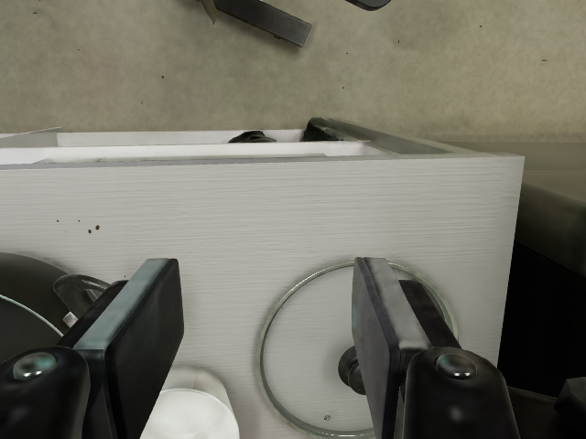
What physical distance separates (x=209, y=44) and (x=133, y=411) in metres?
1.357

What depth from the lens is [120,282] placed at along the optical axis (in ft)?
0.317

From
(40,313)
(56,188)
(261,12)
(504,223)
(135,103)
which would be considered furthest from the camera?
(135,103)

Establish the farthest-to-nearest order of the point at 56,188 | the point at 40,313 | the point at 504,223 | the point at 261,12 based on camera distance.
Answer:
the point at 261,12, the point at 504,223, the point at 56,188, the point at 40,313

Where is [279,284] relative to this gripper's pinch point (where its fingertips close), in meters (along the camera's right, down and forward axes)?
(-0.009, 0.058, 0.405)

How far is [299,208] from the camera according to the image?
490 millimetres

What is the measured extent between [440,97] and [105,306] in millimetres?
1479

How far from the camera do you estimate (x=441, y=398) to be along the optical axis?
0.054m

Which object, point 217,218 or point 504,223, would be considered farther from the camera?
point 504,223

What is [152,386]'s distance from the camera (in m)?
0.084

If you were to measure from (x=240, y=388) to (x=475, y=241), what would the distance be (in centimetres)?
33.3

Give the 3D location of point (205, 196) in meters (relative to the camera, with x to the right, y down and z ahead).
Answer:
(-0.093, -0.025, 0.475)

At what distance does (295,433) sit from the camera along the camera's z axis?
569 mm

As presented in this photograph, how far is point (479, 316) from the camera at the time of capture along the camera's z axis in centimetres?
55.3

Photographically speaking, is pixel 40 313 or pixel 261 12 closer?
pixel 40 313

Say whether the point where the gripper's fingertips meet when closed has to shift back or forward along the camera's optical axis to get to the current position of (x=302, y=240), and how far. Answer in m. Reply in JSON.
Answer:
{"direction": "forward", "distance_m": 0.393}

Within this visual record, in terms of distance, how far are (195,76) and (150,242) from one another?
959 mm

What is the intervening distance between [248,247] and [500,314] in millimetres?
326

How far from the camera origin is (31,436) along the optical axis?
48 mm

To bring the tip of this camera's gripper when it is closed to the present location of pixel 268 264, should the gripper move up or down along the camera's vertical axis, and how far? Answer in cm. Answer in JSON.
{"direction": "down", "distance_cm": 3.4}

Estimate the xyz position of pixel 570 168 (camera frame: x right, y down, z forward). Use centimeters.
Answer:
(54.4, -9.9, 87.0)

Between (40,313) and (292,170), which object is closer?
(40,313)

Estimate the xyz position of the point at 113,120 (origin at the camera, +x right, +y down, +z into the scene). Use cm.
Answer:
(-53.3, -29.6, 132.5)

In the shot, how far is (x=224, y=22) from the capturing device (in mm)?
1288

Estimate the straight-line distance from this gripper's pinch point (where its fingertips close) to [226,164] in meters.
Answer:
0.375

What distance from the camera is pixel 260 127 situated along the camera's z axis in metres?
1.378
